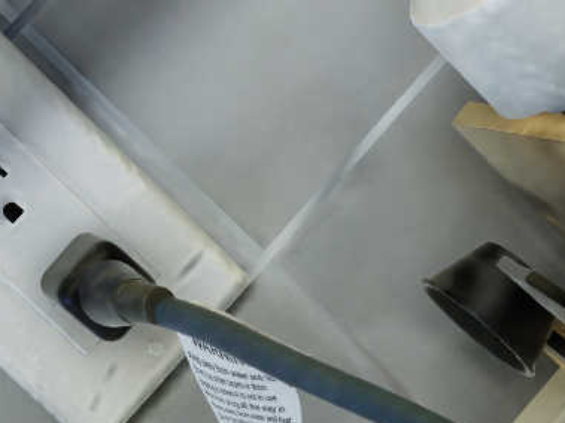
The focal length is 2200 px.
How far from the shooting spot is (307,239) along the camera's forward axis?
678 mm

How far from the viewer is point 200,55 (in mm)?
661

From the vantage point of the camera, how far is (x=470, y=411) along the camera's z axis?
2.300ft

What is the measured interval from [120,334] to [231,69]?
93 millimetres

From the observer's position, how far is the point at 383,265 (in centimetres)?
68.7

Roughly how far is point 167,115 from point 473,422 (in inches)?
5.58

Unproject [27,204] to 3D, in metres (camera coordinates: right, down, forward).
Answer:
(-0.074, -0.002, 0.641)

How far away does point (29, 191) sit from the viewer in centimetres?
64.0

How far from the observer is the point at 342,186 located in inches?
26.77

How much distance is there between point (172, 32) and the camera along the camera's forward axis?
658 mm

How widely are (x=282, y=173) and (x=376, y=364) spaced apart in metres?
0.068

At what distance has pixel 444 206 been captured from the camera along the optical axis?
691 mm

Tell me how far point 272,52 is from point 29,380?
4.84 inches

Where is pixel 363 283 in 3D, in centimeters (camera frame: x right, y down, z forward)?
(2.5, 2.3, 68.5)

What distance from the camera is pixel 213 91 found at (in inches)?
26.14

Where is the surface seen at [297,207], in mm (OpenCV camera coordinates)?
(5, -1, 676)
